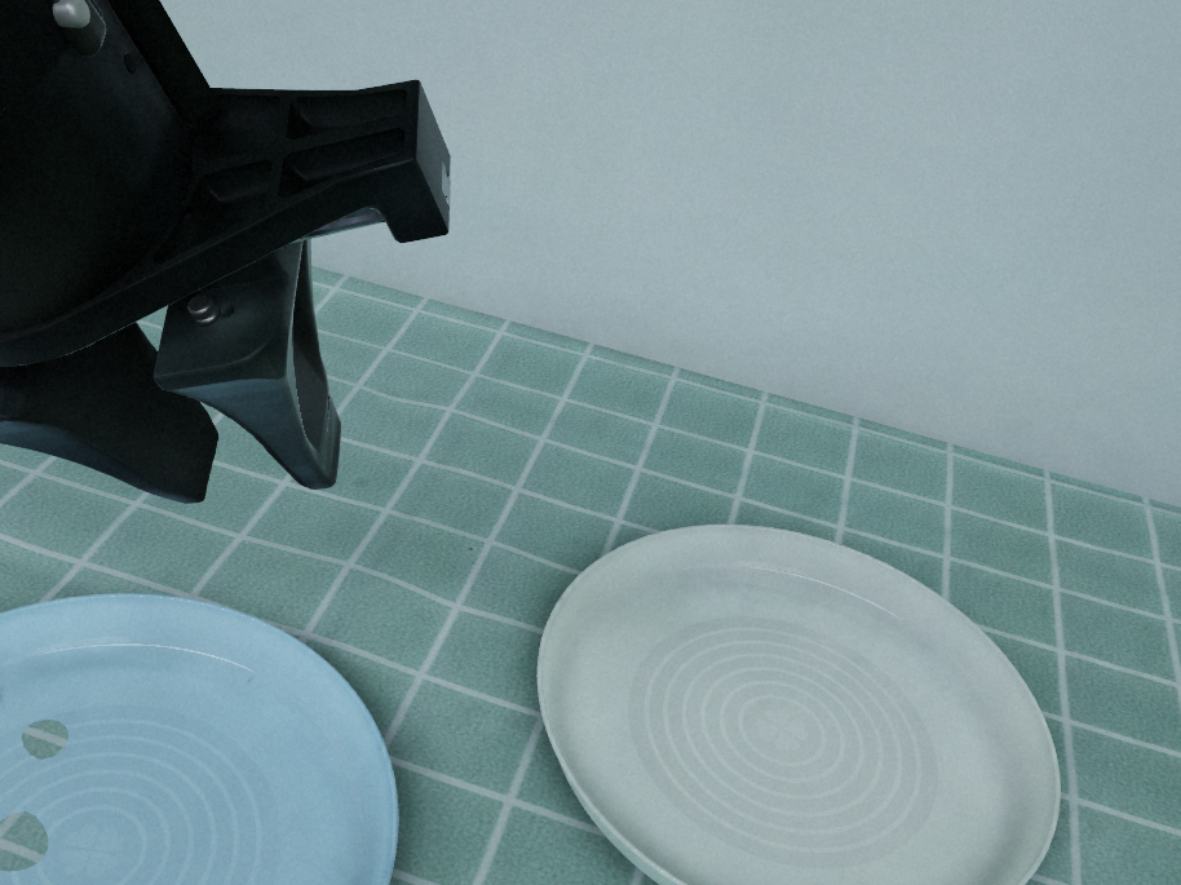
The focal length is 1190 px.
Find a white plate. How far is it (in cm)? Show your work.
Location: (755, 709)
Edge pixels: (550, 615), (1042, 861)
Span in pixels = √((1042 − 550)² + (861 − 615)²) = 550 px
Actual span ≈ 18.4 cm
Distance = focal length × actual span ÷ span in pixels = 1190 × 18.4 ÷ 550 = 39.8 cm
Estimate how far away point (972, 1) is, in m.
0.482
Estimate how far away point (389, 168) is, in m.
0.195
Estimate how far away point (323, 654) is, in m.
0.438
